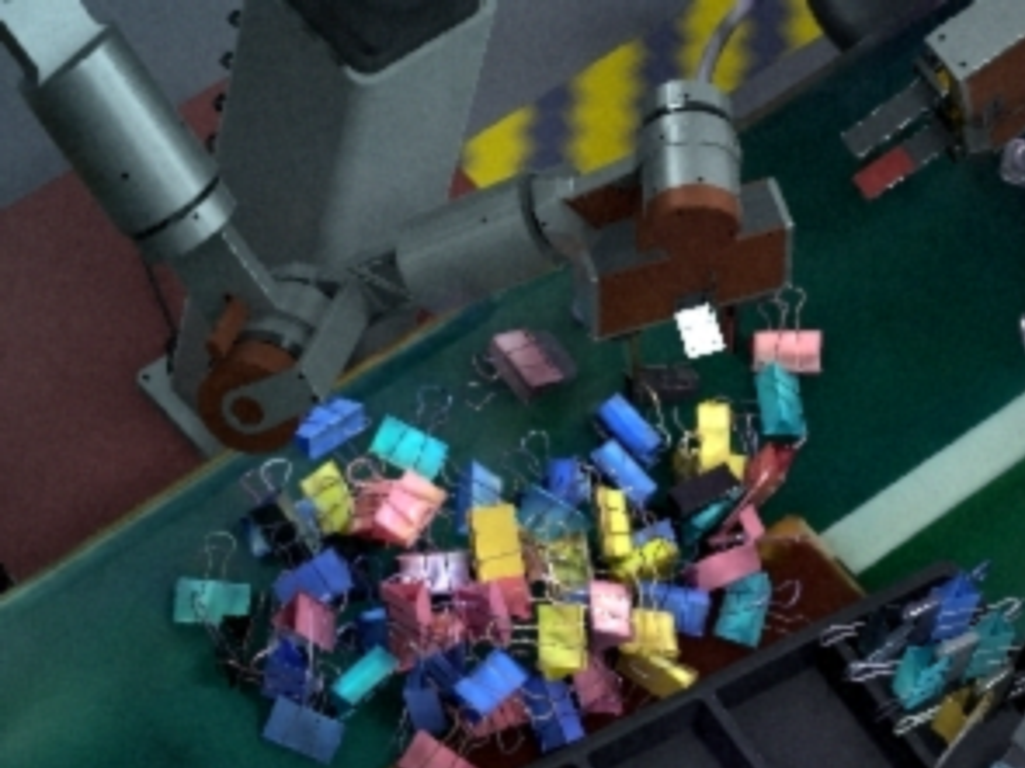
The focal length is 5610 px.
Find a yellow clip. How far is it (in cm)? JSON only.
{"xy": [495, 547], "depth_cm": 406.3}
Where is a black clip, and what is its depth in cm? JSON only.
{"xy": [262, 516], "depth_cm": 407.9}
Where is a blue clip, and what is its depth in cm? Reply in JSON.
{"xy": [488, 696], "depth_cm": 400.5}
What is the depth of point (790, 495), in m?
4.232
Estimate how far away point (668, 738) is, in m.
4.058
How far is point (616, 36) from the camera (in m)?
5.395
